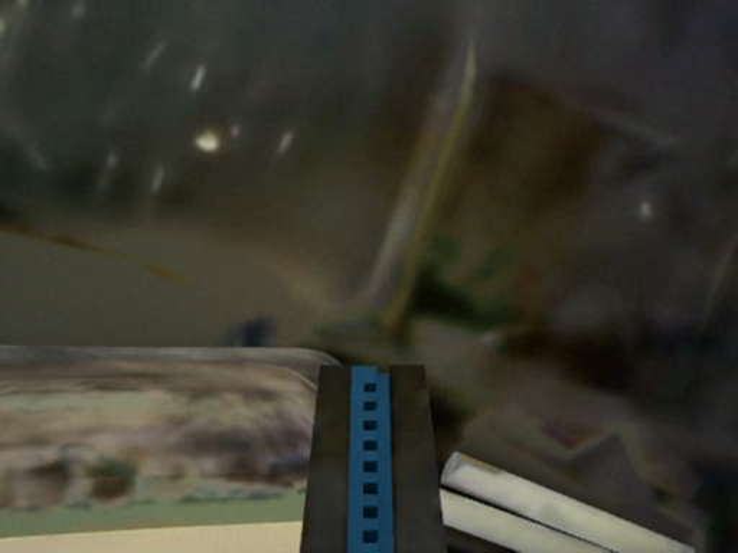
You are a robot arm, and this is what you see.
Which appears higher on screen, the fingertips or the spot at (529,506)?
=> the fingertips
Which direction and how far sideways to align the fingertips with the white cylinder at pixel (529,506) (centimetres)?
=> 8 right
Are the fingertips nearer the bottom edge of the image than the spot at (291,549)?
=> no
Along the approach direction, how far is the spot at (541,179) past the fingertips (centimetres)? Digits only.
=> 25
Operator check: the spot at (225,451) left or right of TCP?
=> left
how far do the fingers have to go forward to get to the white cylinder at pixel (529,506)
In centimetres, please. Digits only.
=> 17
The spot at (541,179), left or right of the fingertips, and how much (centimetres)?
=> 8 right
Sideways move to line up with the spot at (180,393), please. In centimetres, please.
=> 5 left
